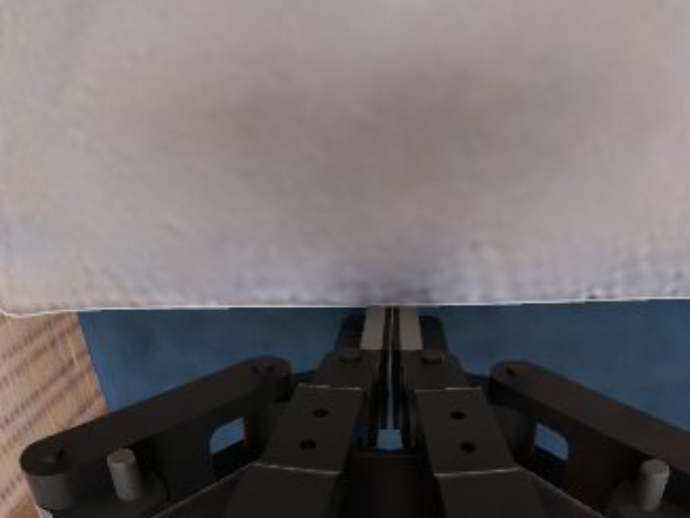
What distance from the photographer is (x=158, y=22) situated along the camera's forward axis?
122mm

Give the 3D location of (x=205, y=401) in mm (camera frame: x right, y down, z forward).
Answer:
(-27, 27, 98)

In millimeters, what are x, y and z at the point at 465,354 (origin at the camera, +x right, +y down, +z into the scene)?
(46, 37, 201)

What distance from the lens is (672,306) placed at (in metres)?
0.187

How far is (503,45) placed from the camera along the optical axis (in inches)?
4.43

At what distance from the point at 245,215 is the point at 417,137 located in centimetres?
4.8

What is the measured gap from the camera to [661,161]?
12.1cm

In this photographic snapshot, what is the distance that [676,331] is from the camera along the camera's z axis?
189 mm

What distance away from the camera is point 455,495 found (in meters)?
0.061

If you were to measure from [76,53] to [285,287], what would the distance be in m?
0.088

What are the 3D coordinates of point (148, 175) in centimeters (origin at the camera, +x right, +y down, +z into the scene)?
(-5.3, -2.2, 13.7)

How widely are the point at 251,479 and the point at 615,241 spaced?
4.39 inches

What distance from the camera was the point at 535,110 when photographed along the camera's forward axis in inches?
4.64

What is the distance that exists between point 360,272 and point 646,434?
82mm

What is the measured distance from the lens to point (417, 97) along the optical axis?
11.9 centimetres

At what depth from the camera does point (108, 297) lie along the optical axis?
0.514ft

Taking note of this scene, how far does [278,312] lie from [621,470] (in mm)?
144
